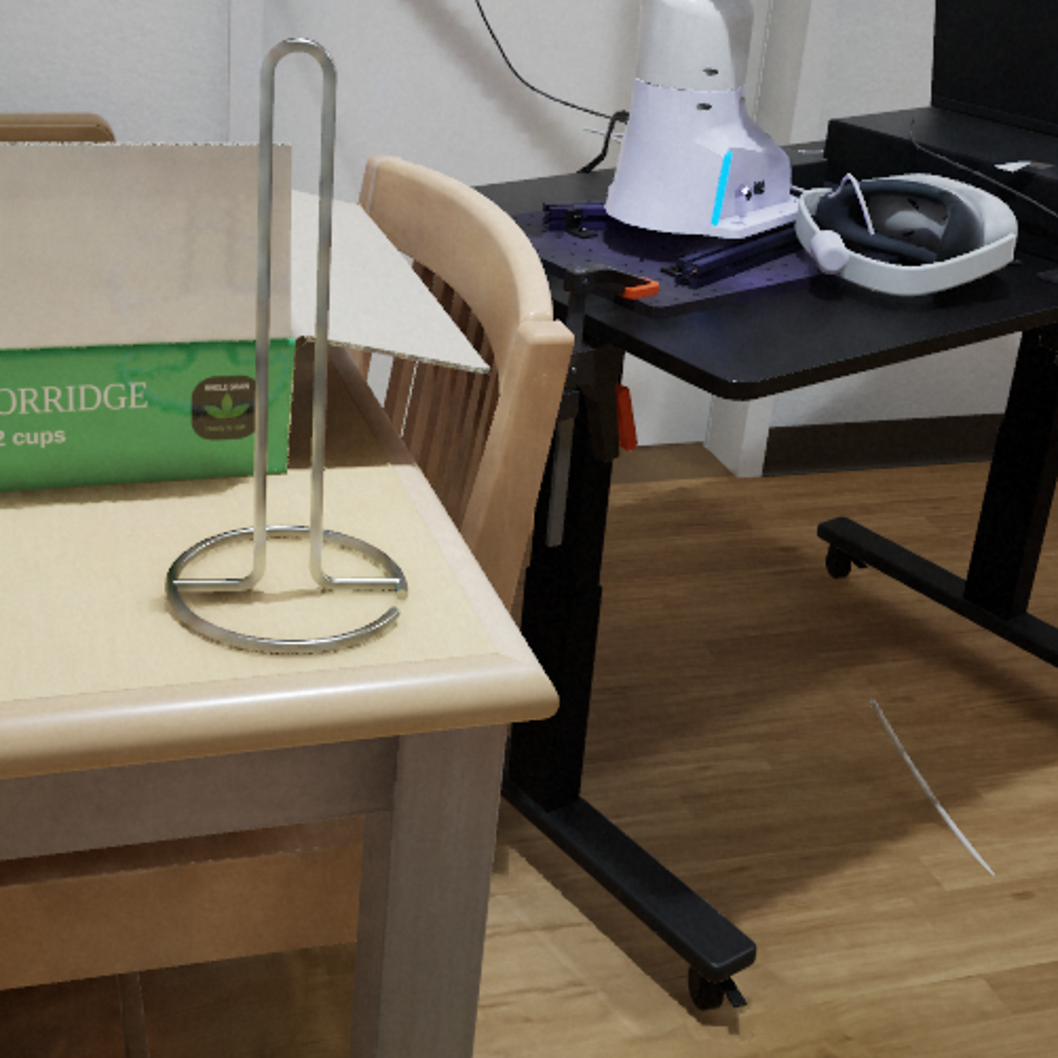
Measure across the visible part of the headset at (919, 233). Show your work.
Actual size ≈ 21.1 cm
Opposite edges: (804, 249), (1015, 221)
Size in pixels = √((1015 − 804)² + (249 − 221)²) = 213 px
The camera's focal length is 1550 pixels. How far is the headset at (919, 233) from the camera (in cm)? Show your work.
Depth = focal length × actual size ÷ size in pixels = 1550 × 21.1 ÷ 213 = 153.5 cm
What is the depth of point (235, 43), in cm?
231.2
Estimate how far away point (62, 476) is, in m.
0.97
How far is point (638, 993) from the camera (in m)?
1.66
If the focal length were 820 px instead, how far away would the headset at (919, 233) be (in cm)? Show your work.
Depth = focal length × actual size ÷ size in pixels = 820 × 21.1 ÷ 213 = 81.2 cm
